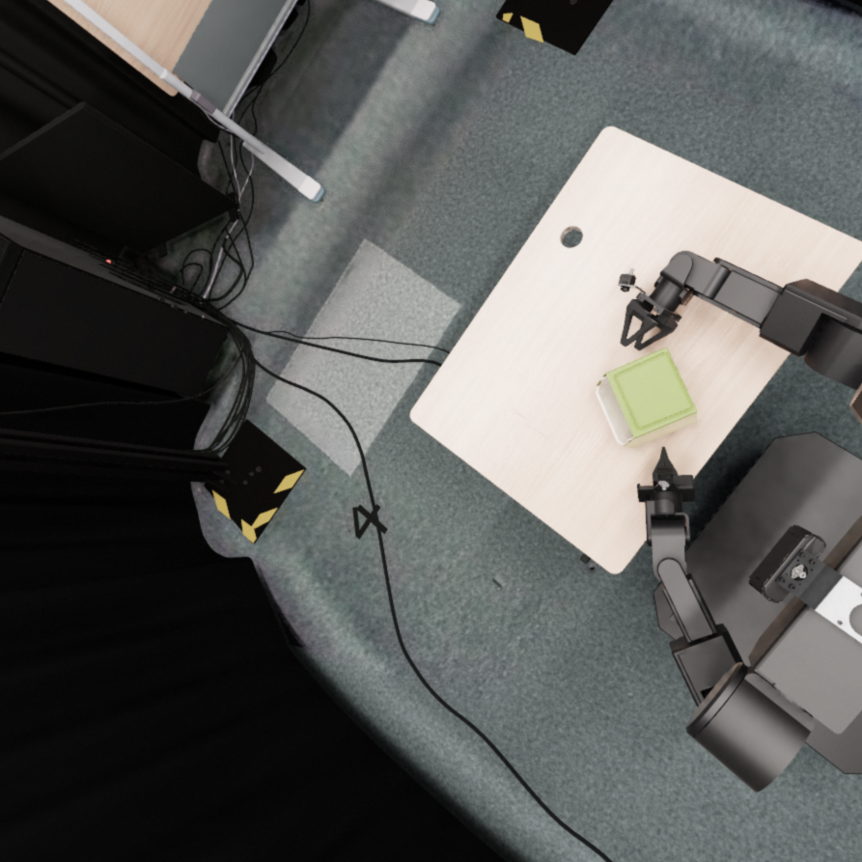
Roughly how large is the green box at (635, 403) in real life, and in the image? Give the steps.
Real span ≈ 16.9 cm
Opposite edges: (606, 416), (684, 383)
Span in pixels = √((684 − 606)² + (416 − 383)²) = 85 px
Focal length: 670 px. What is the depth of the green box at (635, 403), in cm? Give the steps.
Depth = focal length × real span ÷ span in pixels = 670 × 16.9 ÷ 85 = 133.2 cm
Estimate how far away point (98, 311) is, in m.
2.070
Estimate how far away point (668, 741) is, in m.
1.875
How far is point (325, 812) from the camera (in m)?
1.836
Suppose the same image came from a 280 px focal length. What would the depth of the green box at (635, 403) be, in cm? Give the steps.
Depth = focal length × real span ÷ span in pixels = 280 × 16.9 ÷ 85 = 55.7 cm
